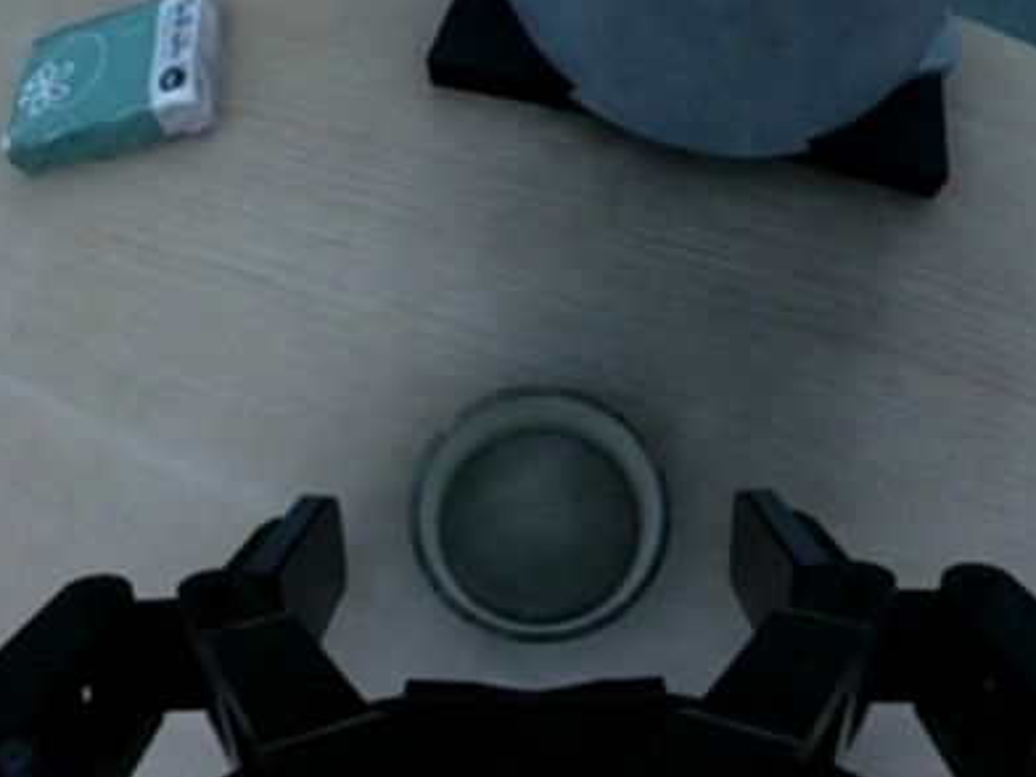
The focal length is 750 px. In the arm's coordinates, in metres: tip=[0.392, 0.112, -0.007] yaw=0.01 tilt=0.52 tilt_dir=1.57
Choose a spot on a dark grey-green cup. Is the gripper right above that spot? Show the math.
Dark grey-green cup: at (548, 519)
Spot straight below the gripper: (537, 546)
Offset right in the image ~ 0.003 m
Offset up in the image ~ 0.006 m
Image right, in the arm's axes = (cos(yaw), sin(yaw)) = (cos(0.01), sin(0.01)) = (1.000, 0.010)
Image up, in the arm's axes = (-sin(yaw), cos(yaw)) = (-0.010, 1.000)
Move = offset right * image right + offset up * image up = 0.003 * (1.000, 0.010) + 0.006 * (-0.010, 1.000) = (0.003, 0.006) m
Goal = tip + move = (0.392, 0.112) + (0.003, 0.006) = (0.395, 0.118) m
Distance to move = sqrt(0.003**2 + 0.006**2) = 0.007 m
Lined up (within 0.02 m)? 0.007 < 0.02, so yes
